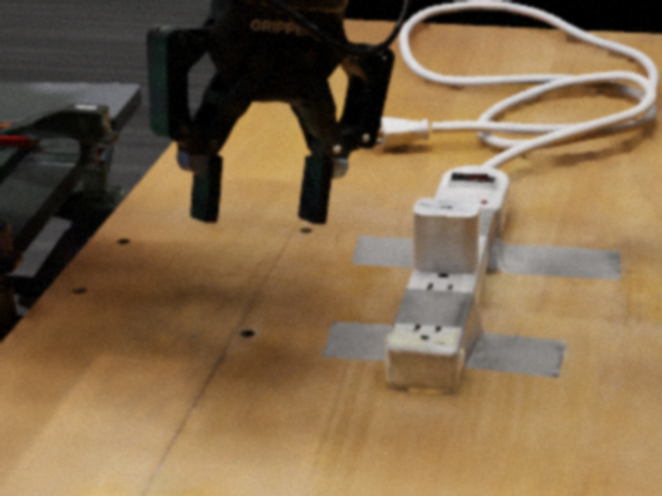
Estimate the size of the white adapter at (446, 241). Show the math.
Real span ≈ 4.8 cm
Opposite edges: (446, 199), (446, 273)
Apparent span = 273 - 199 = 74 px
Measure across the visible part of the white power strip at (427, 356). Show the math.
Real span ≈ 4.6 cm
Opposite edges: (386, 354), (463, 359)
Apparent span = √((463 - 386)² + (359 - 354)²) = 77 px
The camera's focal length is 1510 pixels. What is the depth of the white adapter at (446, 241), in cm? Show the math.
Depth = focal length × real span / apparent span = 1510 × 4.8 / 74 = 97.9 cm
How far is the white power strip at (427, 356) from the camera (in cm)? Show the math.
Depth = focal length × real span / apparent span = 1510 × 4.6 / 77 = 90.2 cm
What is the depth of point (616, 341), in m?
0.959
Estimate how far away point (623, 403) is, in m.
0.891
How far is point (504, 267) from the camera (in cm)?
104.8
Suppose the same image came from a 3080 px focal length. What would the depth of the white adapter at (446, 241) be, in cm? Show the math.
Depth = focal length × real span / apparent span = 3080 × 4.8 / 74 = 199.8 cm
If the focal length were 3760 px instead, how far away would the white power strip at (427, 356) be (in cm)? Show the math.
Depth = focal length × real span / apparent span = 3760 × 4.6 / 77 = 224.6 cm
